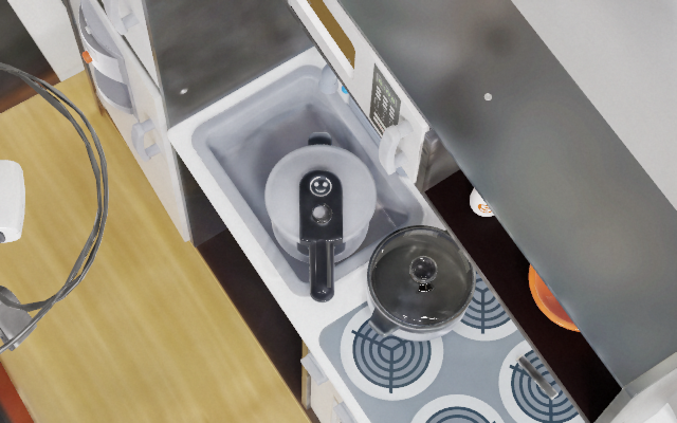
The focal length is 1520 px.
how far away is the grey door seen at (122, 71) from the camera in this shot -> Approx. 6.1 feet.
So how far is the pot lid seen at (403, 272) from the grey door seen at (122, 71)? -> Approx. 1.5 feet.
Could you tell me how far apart the grey pot seen at (416, 335) and the microwave door seen at (353, 71) really are? -> Approx. 1.1 feet.
How far is the microwave door seen at (353, 71) from me, looking through this camera? -> Approx. 5.2 feet.
I want the one farther from the camera, the spot at (19, 181) or the pot lid seen at (403, 272). -> The pot lid seen at (403, 272).
